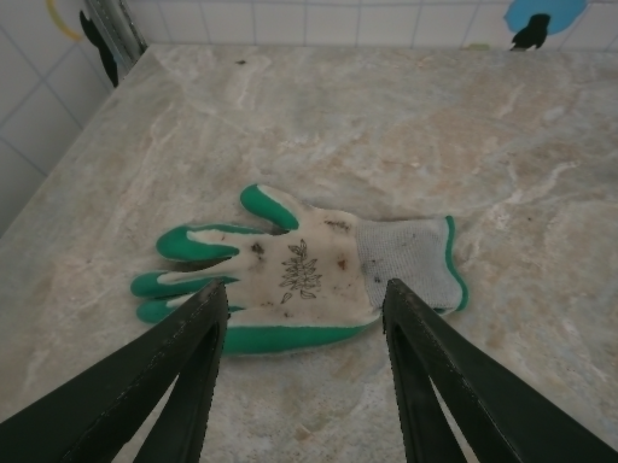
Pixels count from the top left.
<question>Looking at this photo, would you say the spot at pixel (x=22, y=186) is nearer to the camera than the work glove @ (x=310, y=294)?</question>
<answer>No.</answer>
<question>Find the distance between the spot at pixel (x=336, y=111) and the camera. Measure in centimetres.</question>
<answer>31.0 cm.</answer>
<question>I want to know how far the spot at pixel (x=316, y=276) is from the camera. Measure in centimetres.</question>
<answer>19.6 cm.</answer>
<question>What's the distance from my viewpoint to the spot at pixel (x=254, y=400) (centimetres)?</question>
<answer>17.0 cm.</answer>
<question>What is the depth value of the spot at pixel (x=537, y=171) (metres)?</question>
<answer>0.257 m.</answer>
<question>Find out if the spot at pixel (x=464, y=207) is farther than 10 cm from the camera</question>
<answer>Yes.</answer>
